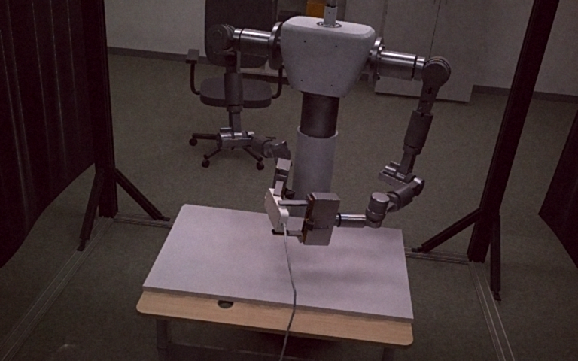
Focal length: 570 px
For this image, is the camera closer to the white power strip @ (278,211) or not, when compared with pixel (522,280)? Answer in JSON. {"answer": true}
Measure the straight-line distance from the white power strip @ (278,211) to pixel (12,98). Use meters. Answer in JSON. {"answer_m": 1.71}
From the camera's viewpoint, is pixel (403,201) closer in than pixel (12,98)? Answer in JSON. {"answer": true}
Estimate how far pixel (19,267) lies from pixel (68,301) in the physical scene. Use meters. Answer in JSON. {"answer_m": 0.38}
